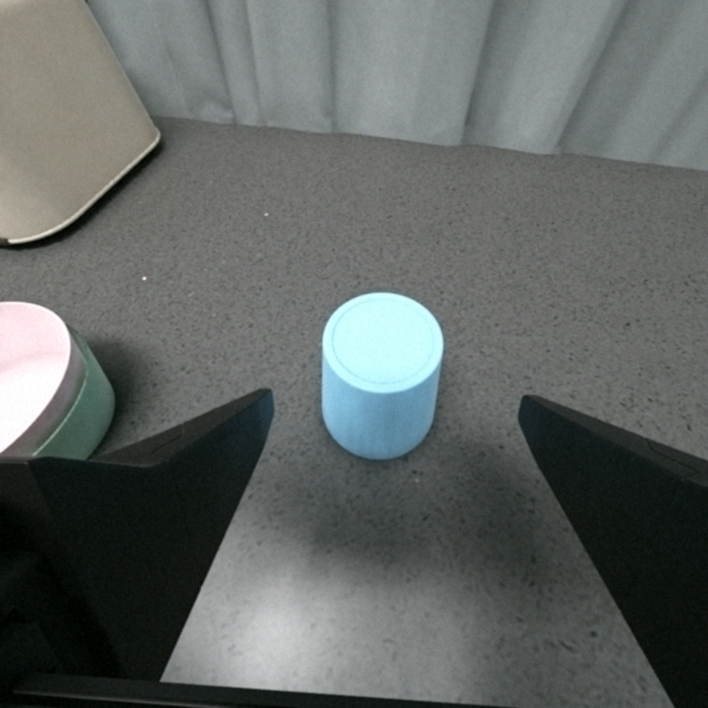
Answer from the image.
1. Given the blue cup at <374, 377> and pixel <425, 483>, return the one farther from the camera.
Pixel <425, 483>, I'd say.
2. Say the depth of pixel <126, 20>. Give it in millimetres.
It's 379 millimetres away.
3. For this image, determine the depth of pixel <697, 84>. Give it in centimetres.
29.6 centimetres or so.
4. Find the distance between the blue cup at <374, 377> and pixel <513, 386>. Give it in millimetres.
Close to 130 millimetres.
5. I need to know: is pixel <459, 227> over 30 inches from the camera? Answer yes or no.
No.
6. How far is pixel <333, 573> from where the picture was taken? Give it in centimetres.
It's about 16.5 centimetres away.
